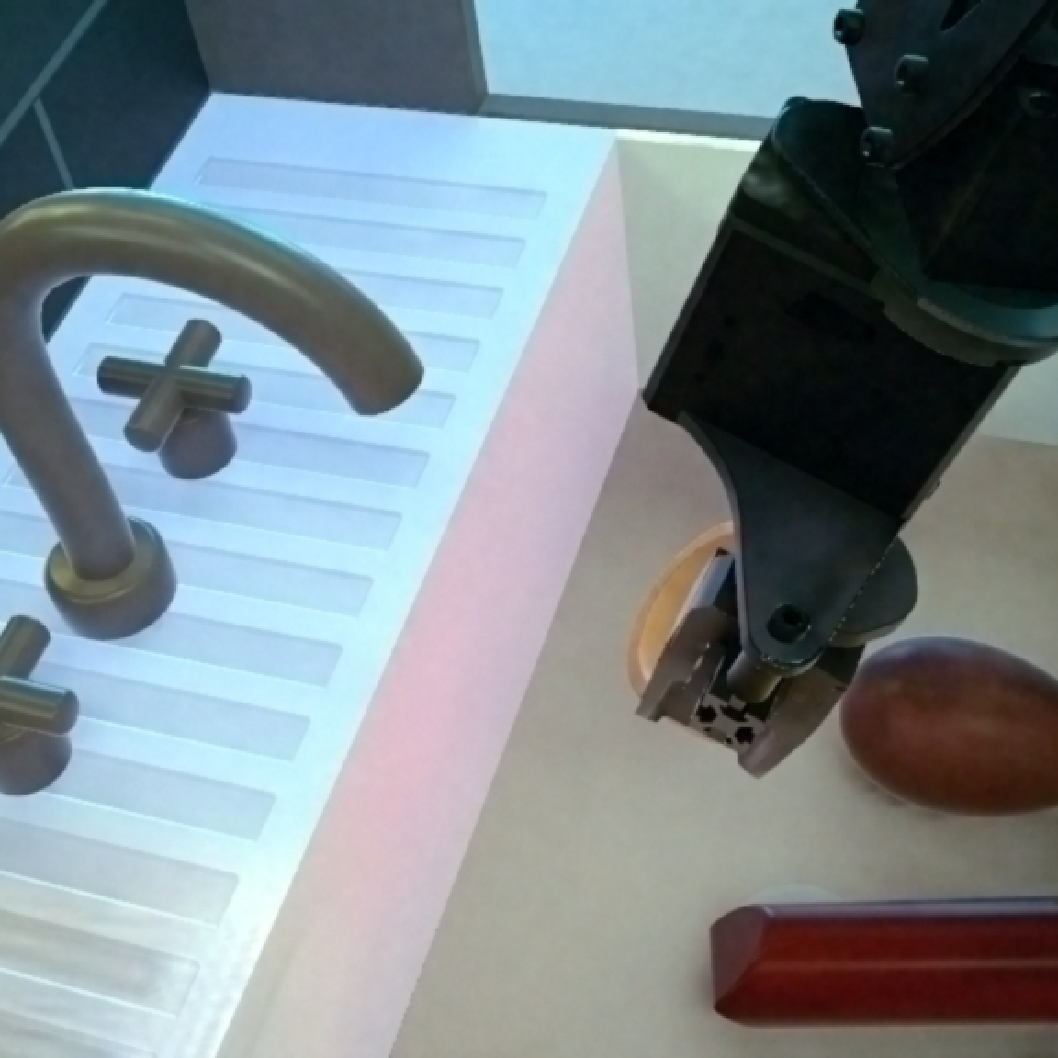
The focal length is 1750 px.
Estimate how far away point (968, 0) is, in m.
0.231
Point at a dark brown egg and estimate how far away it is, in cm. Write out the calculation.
Position in the image: (976, 752)
Opposite edges: (977, 639), (977, 817)
Size in pixels = 817 − 639 = 178 px
Actual size ≈ 4.0 cm
Distance = focal length × actual size / size in pixels = 1750 × 4.0 / 178 = 39.3 cm
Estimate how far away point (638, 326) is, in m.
0.500
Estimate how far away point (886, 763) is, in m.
0.396
